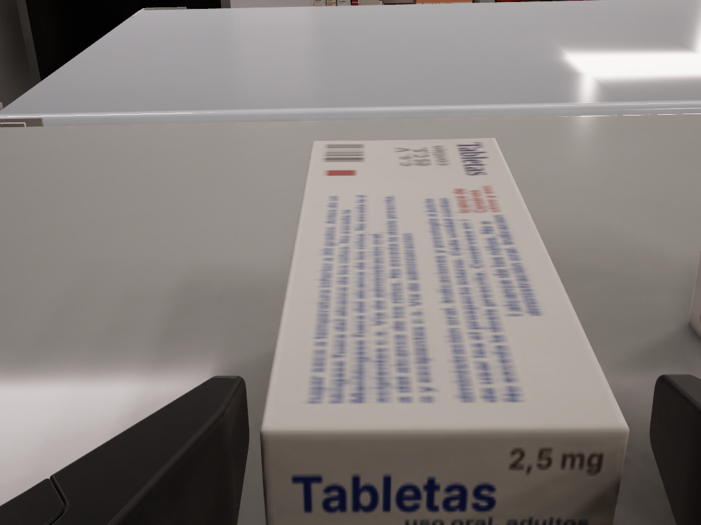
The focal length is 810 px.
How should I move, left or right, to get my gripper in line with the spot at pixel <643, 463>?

right

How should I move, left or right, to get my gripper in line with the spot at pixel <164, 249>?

left

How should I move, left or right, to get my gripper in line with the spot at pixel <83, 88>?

left

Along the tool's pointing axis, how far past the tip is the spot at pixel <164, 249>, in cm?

14.7 cm

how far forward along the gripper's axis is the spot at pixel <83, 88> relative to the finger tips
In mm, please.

352 mm

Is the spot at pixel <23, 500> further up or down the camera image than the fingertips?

down

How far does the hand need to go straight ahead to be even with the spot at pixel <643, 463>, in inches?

1.8 in

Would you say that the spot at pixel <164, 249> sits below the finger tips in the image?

no

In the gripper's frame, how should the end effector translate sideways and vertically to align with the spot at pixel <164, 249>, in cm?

7.8 cm to the left / 2.8 cm down

